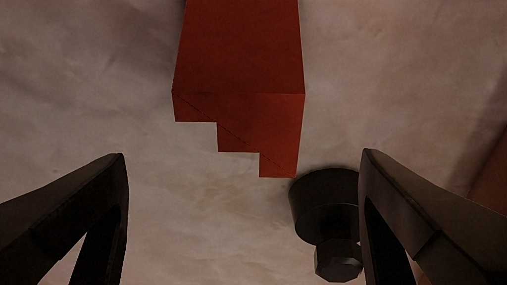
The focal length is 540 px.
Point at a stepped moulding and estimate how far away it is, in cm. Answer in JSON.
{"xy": [229, 74], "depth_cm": 16.6}
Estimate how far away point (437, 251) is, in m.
0.086
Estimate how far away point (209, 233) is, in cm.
31.7
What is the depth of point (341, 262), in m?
0.249
